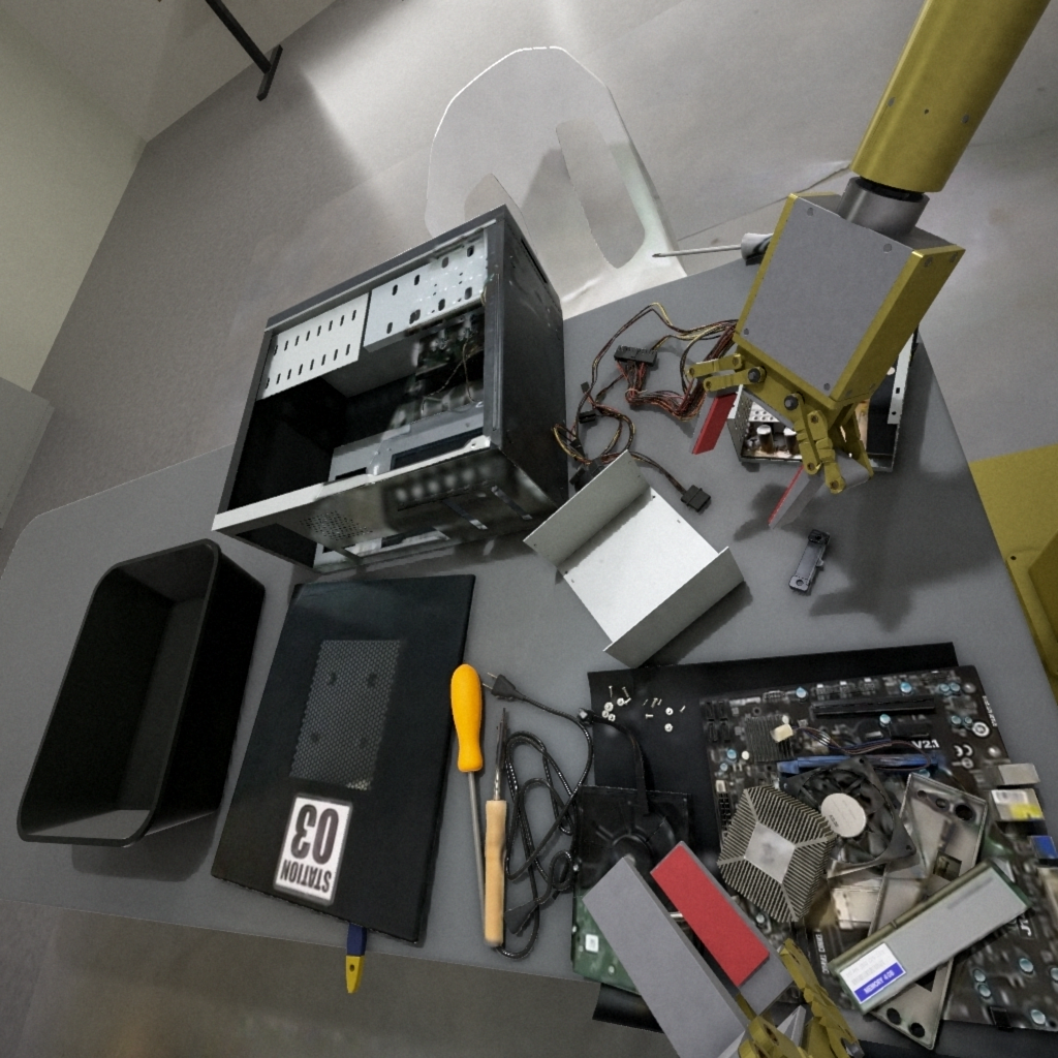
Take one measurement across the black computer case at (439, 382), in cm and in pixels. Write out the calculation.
Physical span ≈ 44.9 cm
Endpoints: (239, 425), (563, 356)
Apparent span = √((563 − 239)² + (425 − 356)²) = 331 px
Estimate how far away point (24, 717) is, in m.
1.050
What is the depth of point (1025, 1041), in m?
0.360
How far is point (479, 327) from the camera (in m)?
0.793
